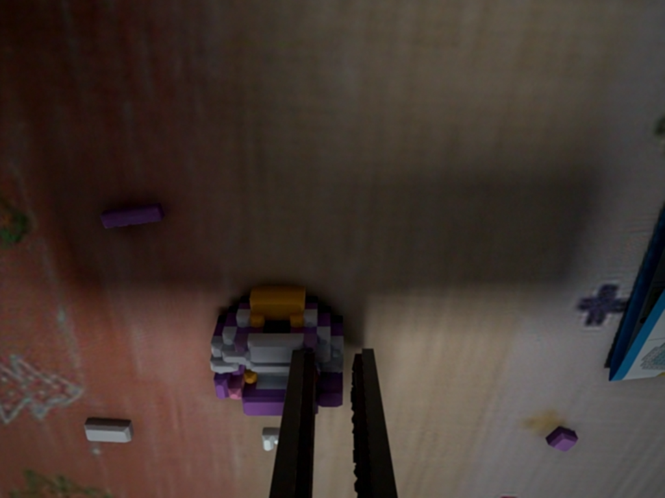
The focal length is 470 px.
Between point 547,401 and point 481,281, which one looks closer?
point 481,281

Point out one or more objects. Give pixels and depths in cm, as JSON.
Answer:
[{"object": "long white brick", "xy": [124, 426], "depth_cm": 17.8}, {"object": "narrow purple brick", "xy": [116, 216], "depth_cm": 12.9}]

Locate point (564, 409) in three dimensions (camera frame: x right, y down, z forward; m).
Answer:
(0.087, 0.061, 0.178)

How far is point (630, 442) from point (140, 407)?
0.630 ft

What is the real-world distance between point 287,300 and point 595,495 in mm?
174

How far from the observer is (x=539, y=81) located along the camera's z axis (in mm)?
114

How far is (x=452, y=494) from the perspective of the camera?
0.208 meters

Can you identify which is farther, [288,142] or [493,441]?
[493,441]

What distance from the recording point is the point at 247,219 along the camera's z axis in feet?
0.440

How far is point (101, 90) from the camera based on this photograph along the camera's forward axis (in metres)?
0.115

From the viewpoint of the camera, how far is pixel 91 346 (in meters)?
0.160

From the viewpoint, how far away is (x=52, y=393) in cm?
17.2

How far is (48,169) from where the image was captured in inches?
4.96

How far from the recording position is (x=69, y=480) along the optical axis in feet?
0.660

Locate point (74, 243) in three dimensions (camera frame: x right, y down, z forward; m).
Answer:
(-0.075, -0.002, 0.138)

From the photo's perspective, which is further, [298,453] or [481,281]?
[481,281]

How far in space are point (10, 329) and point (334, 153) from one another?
122 millimetres

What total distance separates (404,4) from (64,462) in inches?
8.27
